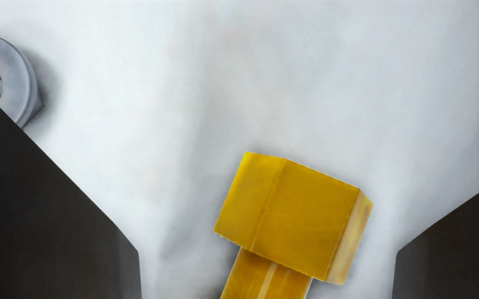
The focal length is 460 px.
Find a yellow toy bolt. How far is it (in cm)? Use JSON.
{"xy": [307, 226], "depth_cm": 8.2}
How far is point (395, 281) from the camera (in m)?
0.09
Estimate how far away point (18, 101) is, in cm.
9.7
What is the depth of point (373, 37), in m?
0.11
